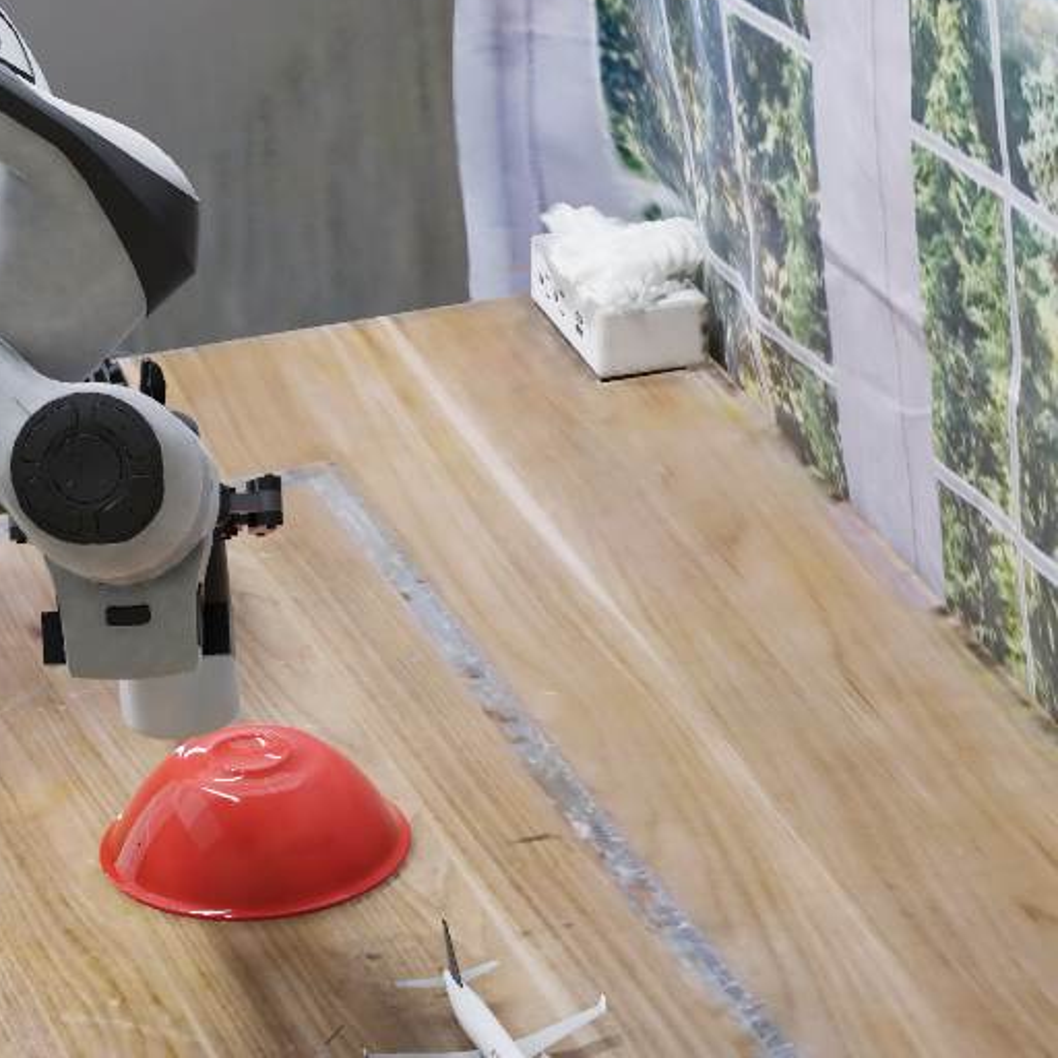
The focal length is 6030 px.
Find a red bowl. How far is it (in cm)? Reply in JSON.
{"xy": [195, 833], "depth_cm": 313.2}
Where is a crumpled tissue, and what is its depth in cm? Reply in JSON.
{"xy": [627, 269], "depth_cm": 372.3}
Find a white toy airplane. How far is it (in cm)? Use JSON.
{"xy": [484, 1032], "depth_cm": 295.5}
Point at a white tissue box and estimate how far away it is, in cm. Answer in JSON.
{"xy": [685, 313], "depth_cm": 371.7}
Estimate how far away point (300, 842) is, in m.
3.127
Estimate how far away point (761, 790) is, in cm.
321.9
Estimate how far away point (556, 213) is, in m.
3.837
